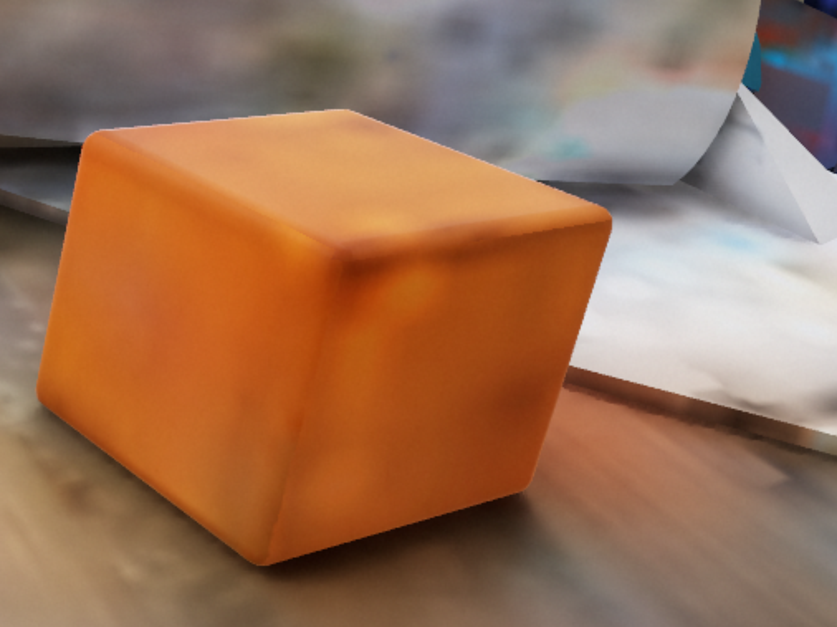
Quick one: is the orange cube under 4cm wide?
no
